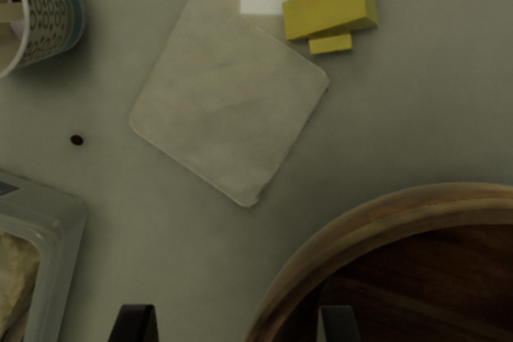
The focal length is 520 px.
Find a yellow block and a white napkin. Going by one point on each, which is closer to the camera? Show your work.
Yellow block: pixel (350, 13), depth: about 34.6 cm
White napkin: pixel (232, 121), depth: about 41.7 cm
Comparison: 34.6 < 41.7
Answer: yellow block
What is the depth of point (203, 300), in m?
0.474
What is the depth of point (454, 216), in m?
0.275
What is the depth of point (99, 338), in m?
0.499
